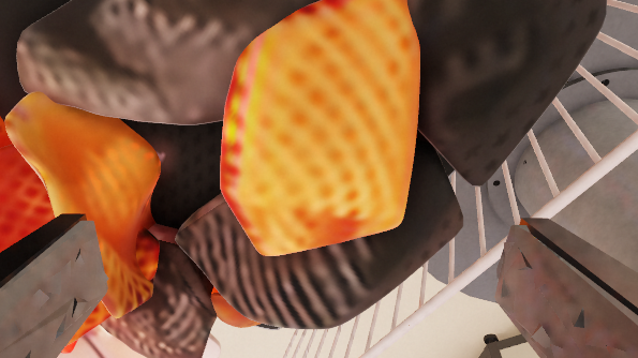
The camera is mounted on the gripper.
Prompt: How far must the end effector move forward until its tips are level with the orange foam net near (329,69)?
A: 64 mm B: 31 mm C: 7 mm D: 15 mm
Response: A

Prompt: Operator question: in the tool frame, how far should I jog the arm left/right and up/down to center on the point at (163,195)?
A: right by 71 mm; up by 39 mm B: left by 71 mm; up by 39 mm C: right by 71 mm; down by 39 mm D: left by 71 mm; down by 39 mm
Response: D

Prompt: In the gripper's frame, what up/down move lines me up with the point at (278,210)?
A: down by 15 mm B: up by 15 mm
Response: A

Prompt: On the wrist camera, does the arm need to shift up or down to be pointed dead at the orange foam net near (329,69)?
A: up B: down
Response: A

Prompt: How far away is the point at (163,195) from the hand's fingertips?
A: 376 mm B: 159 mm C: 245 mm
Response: B

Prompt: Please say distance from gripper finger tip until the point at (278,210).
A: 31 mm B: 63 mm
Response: B

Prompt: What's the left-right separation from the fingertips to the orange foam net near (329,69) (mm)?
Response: Right by 9 mm

